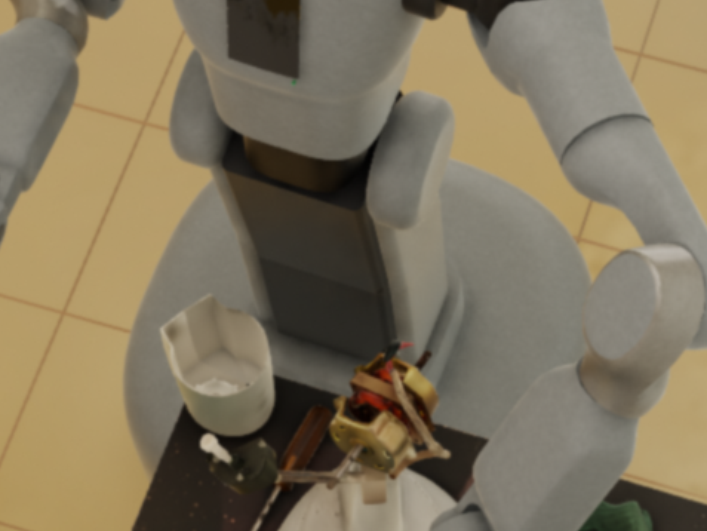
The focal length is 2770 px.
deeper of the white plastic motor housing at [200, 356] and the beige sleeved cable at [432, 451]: white plastic motor housing
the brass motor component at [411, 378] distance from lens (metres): 2.5
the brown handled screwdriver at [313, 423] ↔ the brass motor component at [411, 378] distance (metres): 0.3
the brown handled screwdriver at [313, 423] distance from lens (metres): 2.8
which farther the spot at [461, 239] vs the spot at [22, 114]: spot at [461, 239]
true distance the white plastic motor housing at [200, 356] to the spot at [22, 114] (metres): 0.3
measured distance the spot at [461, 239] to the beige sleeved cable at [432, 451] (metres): 1.0
